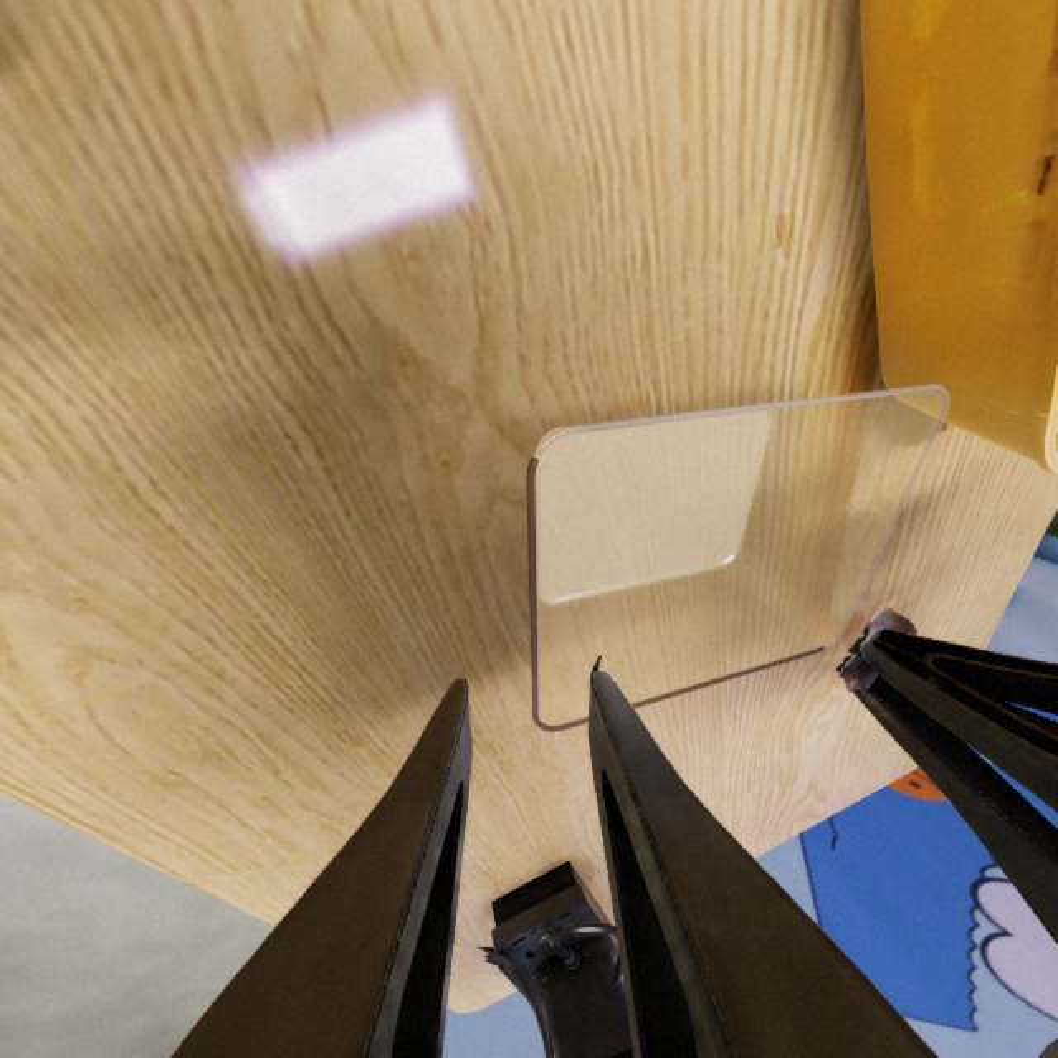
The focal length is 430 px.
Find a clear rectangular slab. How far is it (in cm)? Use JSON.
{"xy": [721, 514], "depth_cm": 19.2}
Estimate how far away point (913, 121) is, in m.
0.118
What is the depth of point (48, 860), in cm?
110.4
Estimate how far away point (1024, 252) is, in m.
0.111
